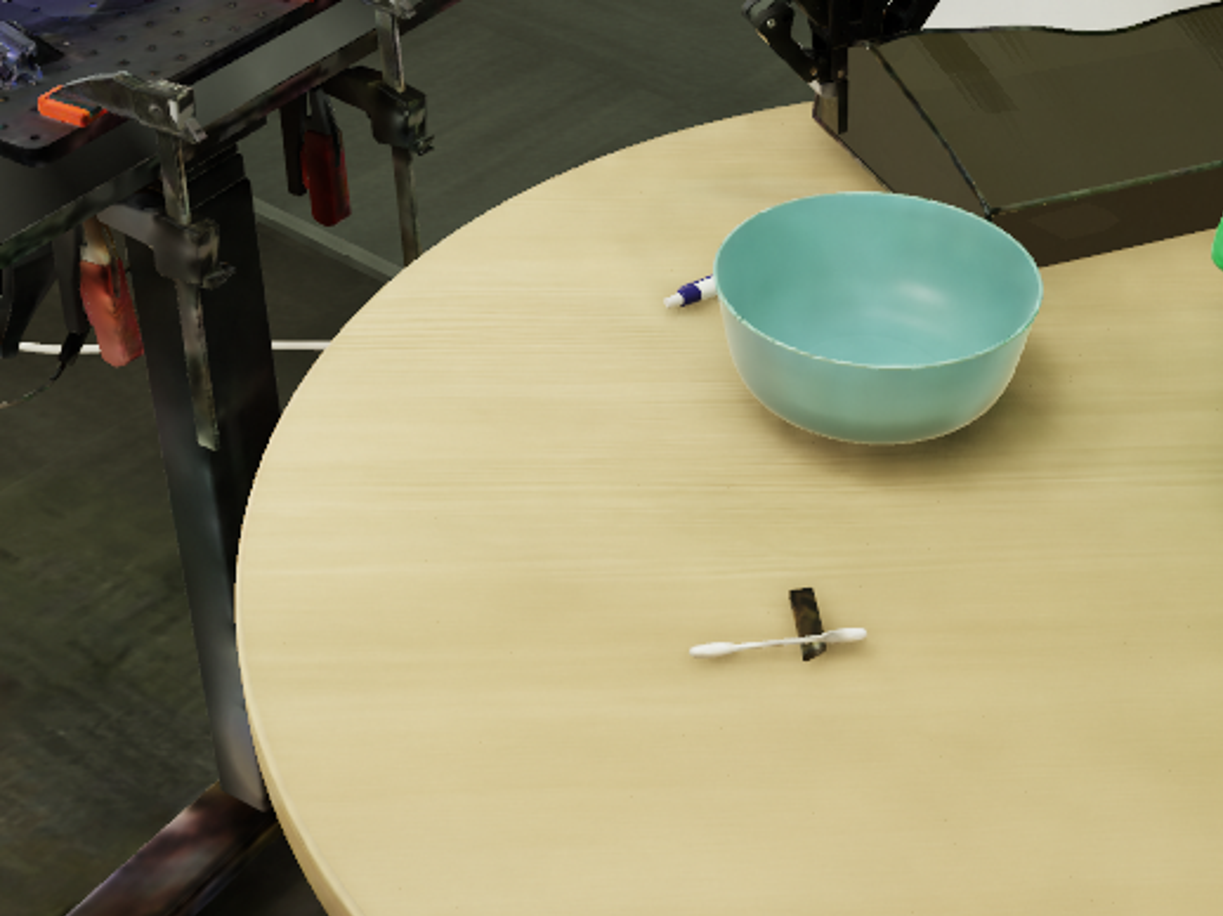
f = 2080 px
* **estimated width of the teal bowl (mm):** 165
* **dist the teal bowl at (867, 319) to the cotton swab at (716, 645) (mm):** 284
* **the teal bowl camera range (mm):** 1159
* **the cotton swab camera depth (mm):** 940
